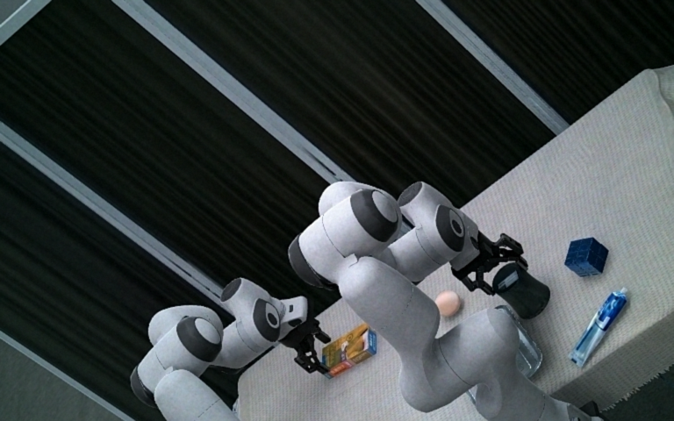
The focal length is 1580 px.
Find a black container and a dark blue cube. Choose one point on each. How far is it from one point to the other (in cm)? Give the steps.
Black container: pixel (510, 286), depth ≈ 336.2 cm
Dark blue cube: pixel (587, 251), depth ≈ 331.3 cm
Offset in the image plane ≈ 17.5 cm
Depth offset = 336.2 - 331.3 = 4.9 cm
Straight-line distance = √(offset in the image plane² + depth offset²) = √(17.5² + 4.9²) = 18.2 cm
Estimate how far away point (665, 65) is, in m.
3.95
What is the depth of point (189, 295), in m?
4.30
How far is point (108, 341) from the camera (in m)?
4.13
